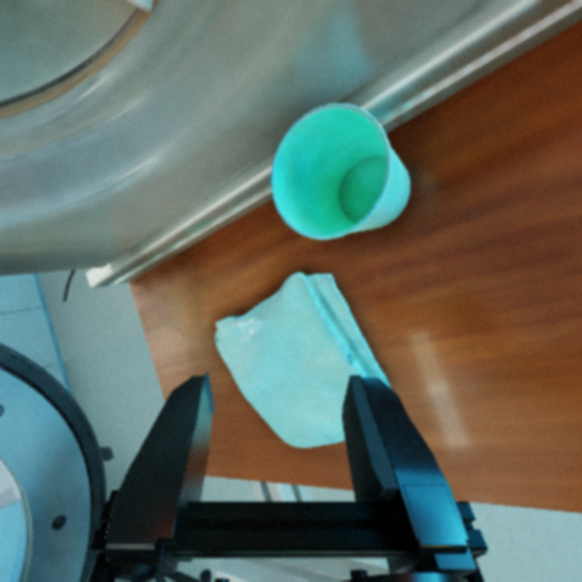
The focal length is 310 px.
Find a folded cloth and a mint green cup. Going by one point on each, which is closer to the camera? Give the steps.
Folded cloth: at (284, 374), depth ≈ 21.5 cm
Mint green cup: at (339, 141), depth ≈ 14.6 cm
Comparison: 14.6 < 21.5
Closer: mint green cup
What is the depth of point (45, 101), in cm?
13.0
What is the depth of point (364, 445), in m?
0.09
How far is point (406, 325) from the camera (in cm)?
17.5
